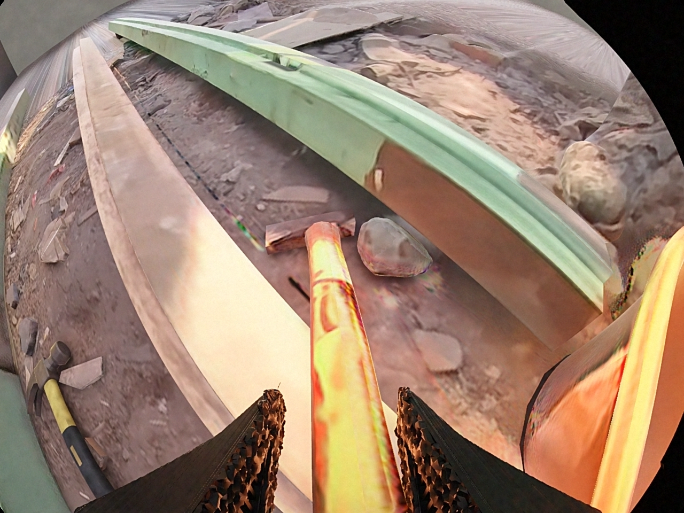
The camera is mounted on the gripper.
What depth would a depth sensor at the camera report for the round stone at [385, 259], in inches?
The depth of the round stone at [385, 259] is 8.5 inches.

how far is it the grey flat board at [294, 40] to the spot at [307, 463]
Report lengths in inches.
Going straight from the grey flat board at [294, 40] to the spot at [307, 463] covers 24.3 inches.

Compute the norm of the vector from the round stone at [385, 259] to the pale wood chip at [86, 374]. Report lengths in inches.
The round stone at [385, 259] and the pale wood chip at [86, 374] sit about 13.7 inches from each other.

